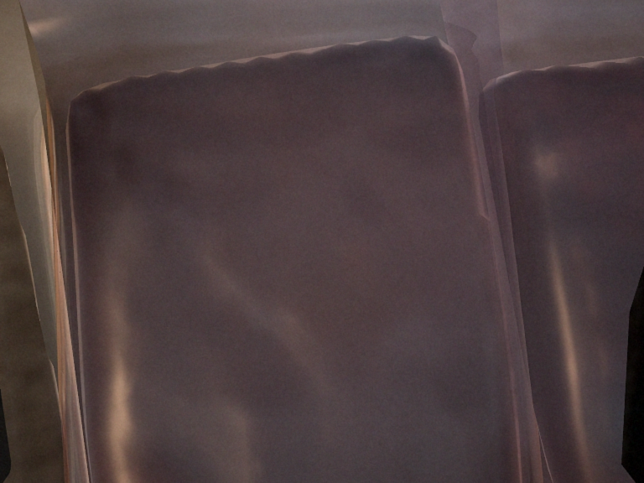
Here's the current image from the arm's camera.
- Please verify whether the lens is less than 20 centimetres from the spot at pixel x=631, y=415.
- Yes.
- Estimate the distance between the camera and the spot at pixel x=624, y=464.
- 7.7 centimetres.
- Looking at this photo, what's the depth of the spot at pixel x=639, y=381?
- 7.3 centimetres.
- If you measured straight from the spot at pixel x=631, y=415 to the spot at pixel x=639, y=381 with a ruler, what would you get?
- 0.5 centimetres.
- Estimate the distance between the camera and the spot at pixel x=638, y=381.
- 7.3 centimetres.
